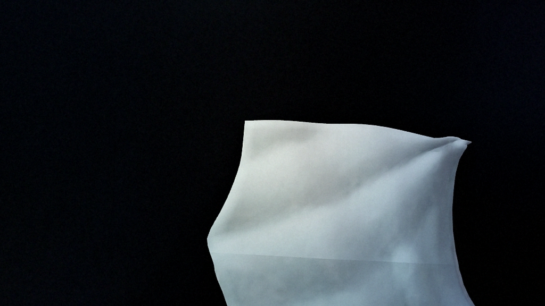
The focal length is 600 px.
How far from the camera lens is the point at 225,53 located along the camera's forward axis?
193 mm

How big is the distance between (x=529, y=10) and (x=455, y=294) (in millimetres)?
95

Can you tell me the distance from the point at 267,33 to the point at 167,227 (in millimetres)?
71

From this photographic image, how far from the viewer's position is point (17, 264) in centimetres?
19.5

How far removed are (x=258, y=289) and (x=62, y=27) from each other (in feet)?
0.344

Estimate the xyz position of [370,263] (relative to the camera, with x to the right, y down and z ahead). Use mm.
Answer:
(30, 34, 182)

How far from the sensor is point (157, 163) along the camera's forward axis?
19.4 centimetres

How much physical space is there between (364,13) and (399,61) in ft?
0.064

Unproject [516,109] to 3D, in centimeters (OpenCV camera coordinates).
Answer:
(7.9, -1.4, 19.5)

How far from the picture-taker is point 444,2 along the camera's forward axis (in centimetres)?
19.4

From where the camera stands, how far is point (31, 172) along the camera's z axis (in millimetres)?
194

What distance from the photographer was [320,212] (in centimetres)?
18.1

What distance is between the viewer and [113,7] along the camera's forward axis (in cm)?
19.3

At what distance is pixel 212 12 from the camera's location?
193 millimetres

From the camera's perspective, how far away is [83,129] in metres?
0.194

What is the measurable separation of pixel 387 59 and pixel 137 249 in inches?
4.01

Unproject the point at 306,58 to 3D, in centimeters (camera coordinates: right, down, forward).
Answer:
(1.1, -3.0, 19.4)

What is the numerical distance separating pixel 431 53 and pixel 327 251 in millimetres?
73
